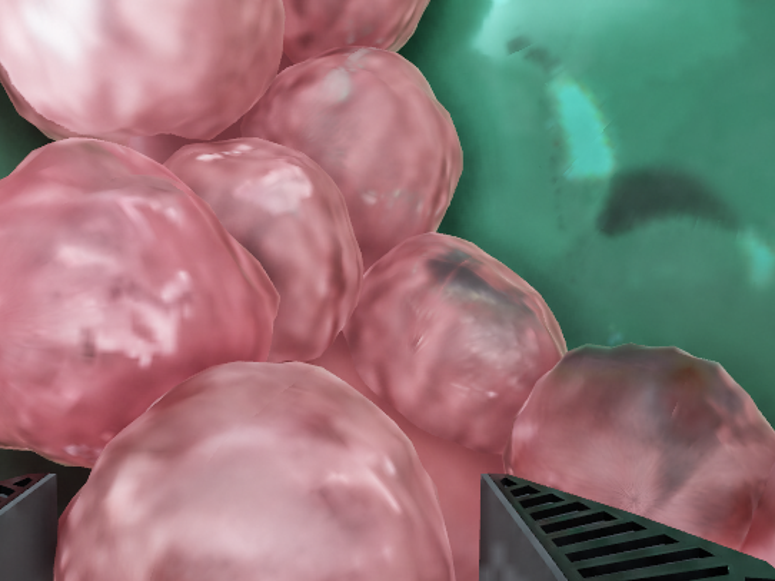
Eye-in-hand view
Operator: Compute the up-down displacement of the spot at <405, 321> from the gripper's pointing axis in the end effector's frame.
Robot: Up 3.4 centimeters.
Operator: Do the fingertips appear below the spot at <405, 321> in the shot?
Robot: Yes.
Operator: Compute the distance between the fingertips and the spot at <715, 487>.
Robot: 8.6 centimeters.
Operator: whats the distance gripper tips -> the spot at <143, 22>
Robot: 10.7 centimeters.
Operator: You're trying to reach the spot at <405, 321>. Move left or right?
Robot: Right.
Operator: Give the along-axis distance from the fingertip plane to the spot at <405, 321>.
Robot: 5.6 centimeters.
